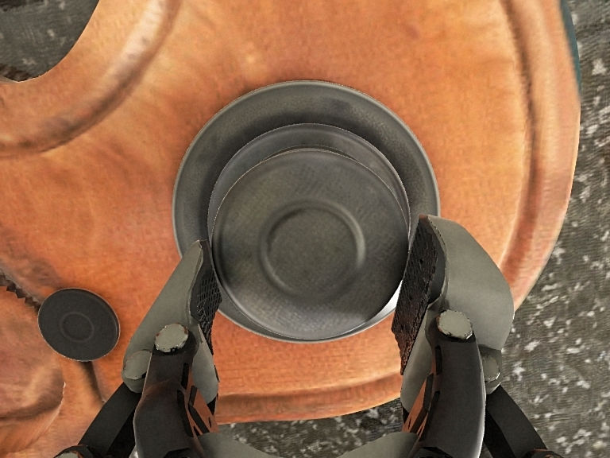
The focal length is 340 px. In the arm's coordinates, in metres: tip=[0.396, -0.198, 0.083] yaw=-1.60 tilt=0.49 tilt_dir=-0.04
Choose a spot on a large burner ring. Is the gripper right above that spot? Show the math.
Large burner ring: at (243, 122)
Where the gripper would land: (309, 224)
Error right in the picture ~ -0.029 m
Error up in the picture ~ 0.047 m
Picture right, in the arm's axes = (cos(yaw), sin(yaw)) = (cos(-1.60), sin(-1.60)) = (-0.029, -1.000)
Picture up, in the arm's axes = (-sin(yaw), cos(yaw)) = (1.000, -0.029)
Move = error right * picture right + error up * picture up = -0.029 * (-0.029, -1.000) + 0.047 * (1.000, -0.029) = (0.048, 0.028) m
Goal = tip + move = (0.396, -0.198) + (0.048, 0.028) = (0.444, -0.170) m
Length of the move = sqrt(0.048**2 + 0.028**2) = 0.056 m
Lined up (within 0.02 m)? 0.056 >= 0.02, so no
